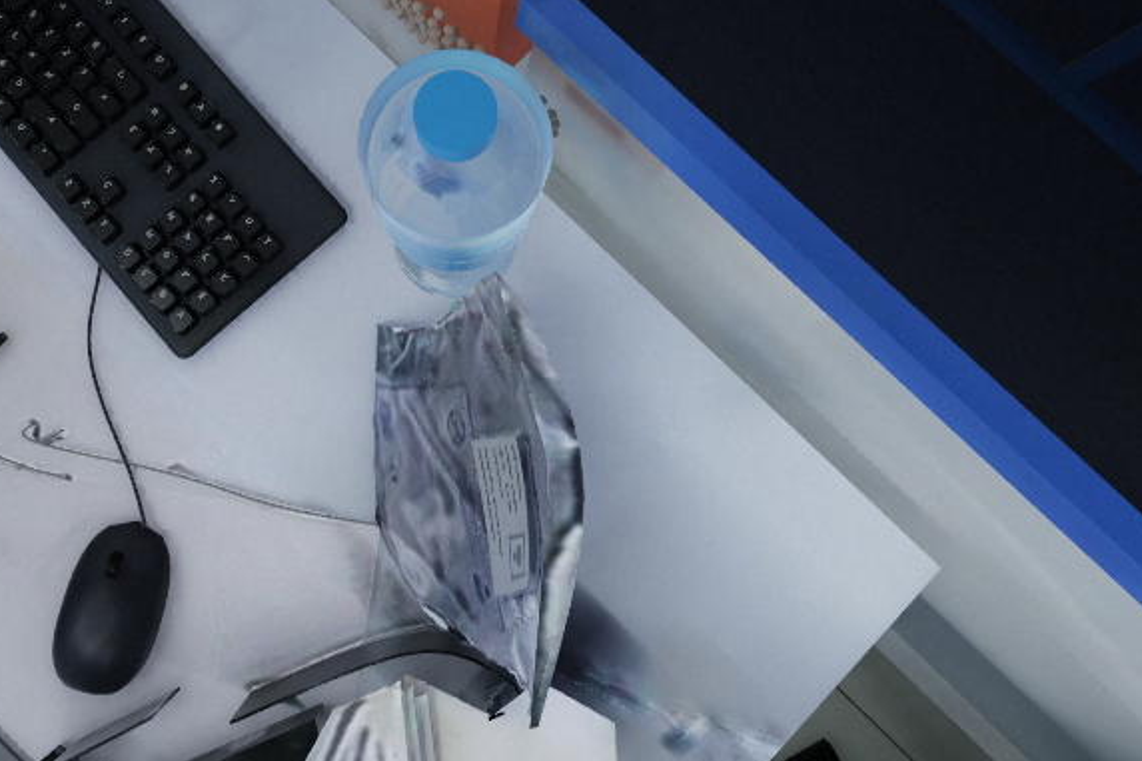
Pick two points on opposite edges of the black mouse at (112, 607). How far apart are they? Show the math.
Real size ≈ 6.2 cm
Edge pixels: (63, 593), (161, 621)
Apparent size = √((161 - 63)² + (621 - 593)²) = 102 px
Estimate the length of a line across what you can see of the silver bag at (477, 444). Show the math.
Real size ≈ 20.8 cm
Edge pixels: (471, 290), (486, 656)
Apparent size = √((486 - 471)² + (656 - 290)²) = 366 px
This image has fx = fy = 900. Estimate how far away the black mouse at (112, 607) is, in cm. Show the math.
Distance = focal length · real size / apparent size = 900 · 6.2 / 102 = 54.7 cm
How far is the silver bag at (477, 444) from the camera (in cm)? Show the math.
Distance = focal length · real size / apparent size = 900 · 20.8 / 366 = 51.1 cm
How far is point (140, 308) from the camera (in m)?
0.594
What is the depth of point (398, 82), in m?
0.402
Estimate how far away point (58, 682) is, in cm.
57.5
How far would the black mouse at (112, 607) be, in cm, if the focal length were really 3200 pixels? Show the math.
Distance = focal length · real size / apparent size = 3200 · 6.2 / 102 = 194.5 cm
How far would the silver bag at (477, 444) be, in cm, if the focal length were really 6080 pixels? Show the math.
Distance = focal length · real size / apparent size = 6080 · 20.8 / 366 = 345.5 cm
